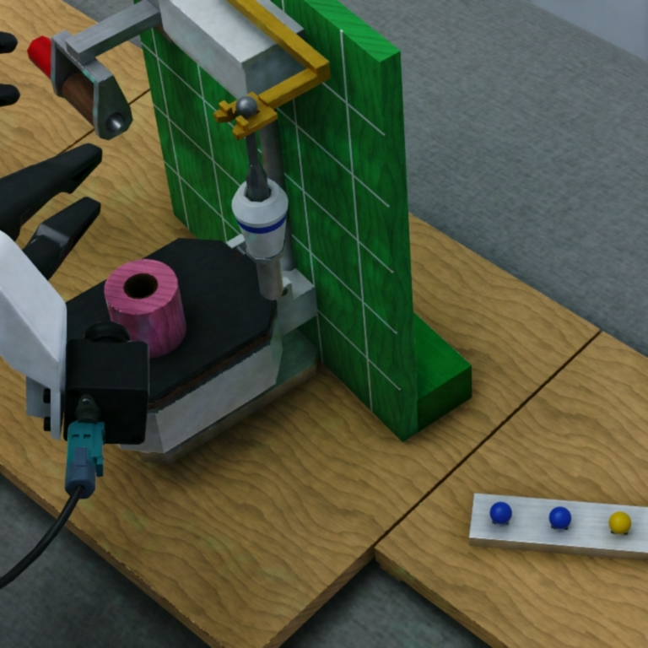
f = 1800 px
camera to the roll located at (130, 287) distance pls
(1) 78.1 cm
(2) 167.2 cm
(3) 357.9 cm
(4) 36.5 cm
(1) 78.1 cm
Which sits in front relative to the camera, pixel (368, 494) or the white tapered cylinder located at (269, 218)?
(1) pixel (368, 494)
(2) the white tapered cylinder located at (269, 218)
(2) the white tapered cylinder located at (269, 218)
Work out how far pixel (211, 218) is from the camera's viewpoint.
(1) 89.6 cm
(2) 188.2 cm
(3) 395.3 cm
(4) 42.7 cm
(1) 89.6 cm
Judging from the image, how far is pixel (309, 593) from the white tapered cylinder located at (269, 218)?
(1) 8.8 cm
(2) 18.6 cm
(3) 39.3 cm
(2) 18.6 cm
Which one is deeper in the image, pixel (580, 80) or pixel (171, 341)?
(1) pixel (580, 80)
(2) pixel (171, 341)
(1) pixel (580, 80)
